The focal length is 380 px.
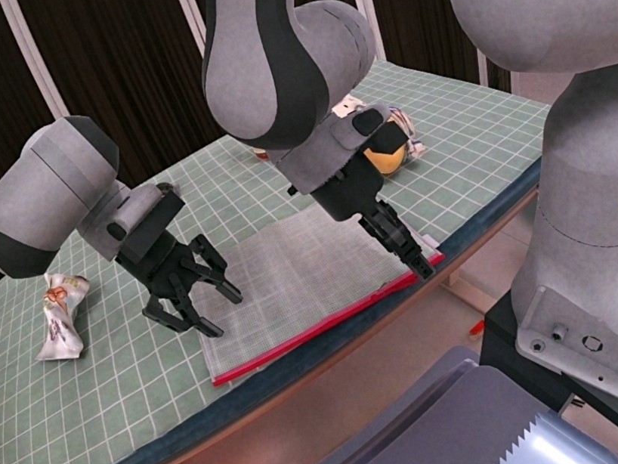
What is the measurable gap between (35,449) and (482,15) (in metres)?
0.712

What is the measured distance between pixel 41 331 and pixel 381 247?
663 millimetres

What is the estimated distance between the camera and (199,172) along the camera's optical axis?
2.909ft

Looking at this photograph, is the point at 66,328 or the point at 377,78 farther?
the point at 377,78

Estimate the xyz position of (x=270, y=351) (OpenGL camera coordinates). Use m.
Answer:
(-0.049, -0.148, -0.455)

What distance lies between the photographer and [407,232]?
0.372 meters

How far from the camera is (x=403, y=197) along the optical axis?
60.0cm

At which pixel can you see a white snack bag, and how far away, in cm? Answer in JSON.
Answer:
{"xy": [70, 294], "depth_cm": 57.9}

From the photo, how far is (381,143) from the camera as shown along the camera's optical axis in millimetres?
370

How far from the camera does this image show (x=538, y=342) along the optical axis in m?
0.331

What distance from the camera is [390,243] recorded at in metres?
0.371

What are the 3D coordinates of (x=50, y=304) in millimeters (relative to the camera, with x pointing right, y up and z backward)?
(-444, -130, -542)

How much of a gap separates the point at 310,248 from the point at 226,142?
505 millimetres

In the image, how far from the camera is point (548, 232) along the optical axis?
28.0 centimetres

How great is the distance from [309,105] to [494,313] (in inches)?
11.80

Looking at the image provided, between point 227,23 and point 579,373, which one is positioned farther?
point 579,373

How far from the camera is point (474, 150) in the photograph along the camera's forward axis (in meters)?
0.640

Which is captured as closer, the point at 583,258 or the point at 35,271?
the point at 583,258
